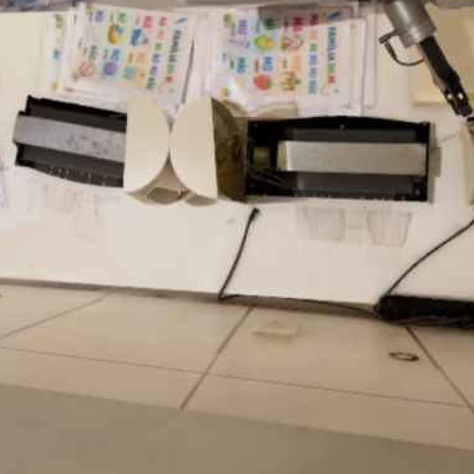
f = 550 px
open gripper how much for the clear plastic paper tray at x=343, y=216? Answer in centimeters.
11

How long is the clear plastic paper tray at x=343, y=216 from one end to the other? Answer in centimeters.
19

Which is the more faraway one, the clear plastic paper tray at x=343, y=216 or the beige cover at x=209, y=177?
clear plastic paper tray

